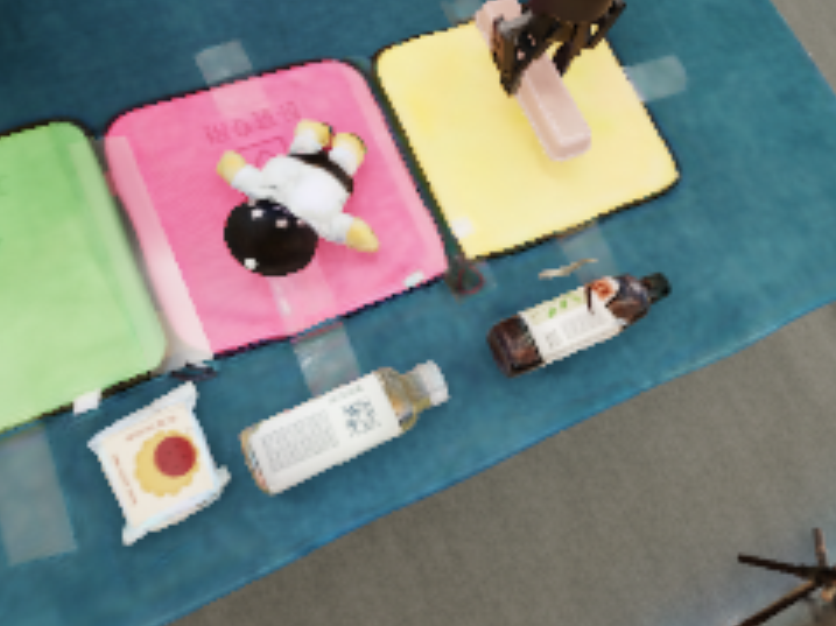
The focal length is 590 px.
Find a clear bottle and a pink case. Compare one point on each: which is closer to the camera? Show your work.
Clear bottle: at (271, 449), depth ≈ 49.7 cm
Pink case: at (561, 134), depth ≈ 60.6 cm
Depths: 49.7 < 60.6
Closer: clear bottle
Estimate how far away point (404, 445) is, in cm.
57.1
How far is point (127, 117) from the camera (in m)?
0.629
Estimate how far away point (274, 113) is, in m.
0.652
